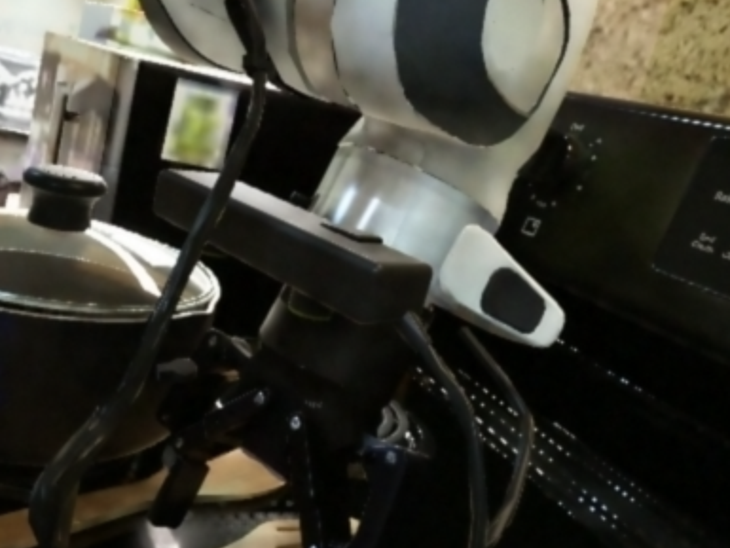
Operator: Which of pixel 46,482 and pixel 638,291 is at the greater distance from the camera?
Robot: pixel 638,291
Operator: Depth estimate for pixel 702,179, please. Report lengths in cm.
Robot: about 56.0cm
Operator: Please tell me the depth of pixel 586,247 as seen from the camera. Report lengths in cm.
Robot: about 62.0cm
Operator: Estimate the true distance between pixel 586,247 and pixel 569,514. Report lengths in cm.
Robot: about 19.5cm
